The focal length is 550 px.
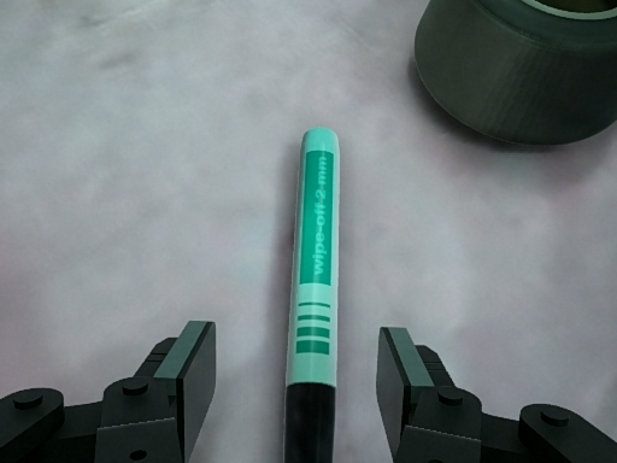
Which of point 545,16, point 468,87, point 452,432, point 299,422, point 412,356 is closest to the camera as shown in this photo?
point 452,432

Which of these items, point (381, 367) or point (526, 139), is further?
point (526, 139)

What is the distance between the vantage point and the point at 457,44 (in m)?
0.22

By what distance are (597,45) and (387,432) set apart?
0.15m

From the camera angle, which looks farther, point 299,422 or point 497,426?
point 299,422

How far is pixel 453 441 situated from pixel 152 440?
47 mm

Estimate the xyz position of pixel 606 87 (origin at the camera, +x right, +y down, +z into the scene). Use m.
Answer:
(0.113, -0.055, 0.208)

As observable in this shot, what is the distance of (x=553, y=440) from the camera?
9.6cm

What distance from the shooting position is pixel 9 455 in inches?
3.59

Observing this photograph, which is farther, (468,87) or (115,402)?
(468,87)

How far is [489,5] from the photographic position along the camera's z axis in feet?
0.66

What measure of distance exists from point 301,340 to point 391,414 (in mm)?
51

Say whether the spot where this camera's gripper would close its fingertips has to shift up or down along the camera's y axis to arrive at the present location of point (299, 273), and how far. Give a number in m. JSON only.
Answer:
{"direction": "up", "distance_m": 0.022}

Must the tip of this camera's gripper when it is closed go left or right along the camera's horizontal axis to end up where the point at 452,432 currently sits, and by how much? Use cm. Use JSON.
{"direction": "right", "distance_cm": 2.9}

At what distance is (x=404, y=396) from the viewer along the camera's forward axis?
117 millimetres

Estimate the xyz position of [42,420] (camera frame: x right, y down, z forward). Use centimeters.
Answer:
(-4.8, 3.4, 9.8)

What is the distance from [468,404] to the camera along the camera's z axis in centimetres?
10.8

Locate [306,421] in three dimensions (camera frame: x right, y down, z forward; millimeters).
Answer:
(-1, 57, 163)

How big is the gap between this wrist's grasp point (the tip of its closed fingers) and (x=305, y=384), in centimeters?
2.1

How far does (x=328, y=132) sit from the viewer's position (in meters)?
0.22

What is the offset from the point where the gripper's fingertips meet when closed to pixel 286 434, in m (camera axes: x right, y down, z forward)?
(-0.003, 0.025, 0.015)

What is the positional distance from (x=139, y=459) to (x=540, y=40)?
0.19 m

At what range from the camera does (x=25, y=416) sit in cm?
9.8

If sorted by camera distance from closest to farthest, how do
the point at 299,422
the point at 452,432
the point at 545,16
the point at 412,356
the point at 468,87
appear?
the point at 452,432, the point at 412,356, the point at 299,422, the point at 545,16, the point at 468,87

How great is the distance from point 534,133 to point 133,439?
19.6cm

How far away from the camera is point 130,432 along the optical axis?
0.282ft

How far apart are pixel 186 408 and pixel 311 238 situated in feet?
0.28
